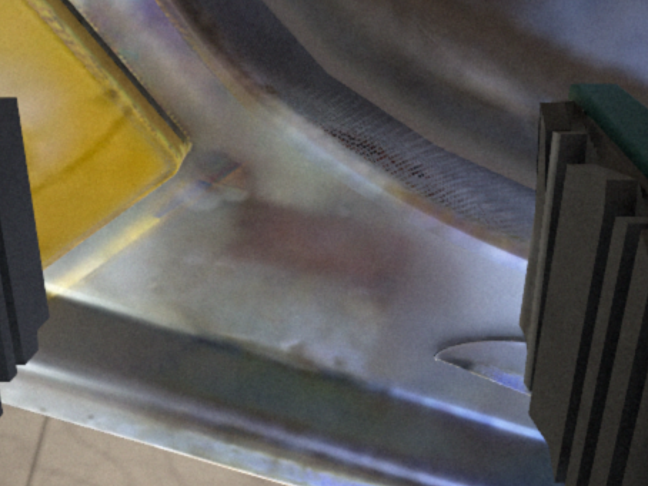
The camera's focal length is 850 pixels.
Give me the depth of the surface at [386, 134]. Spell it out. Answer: Two hundred fifty-one millimetres.
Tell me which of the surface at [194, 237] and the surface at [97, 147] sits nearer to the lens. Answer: The surface at [97, 147].
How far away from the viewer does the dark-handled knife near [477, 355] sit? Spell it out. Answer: Two hundred forty-four millimetres.
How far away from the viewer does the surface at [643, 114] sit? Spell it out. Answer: Sixty-six millimetres.
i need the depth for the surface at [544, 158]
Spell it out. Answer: Sixty-eight millimetres.
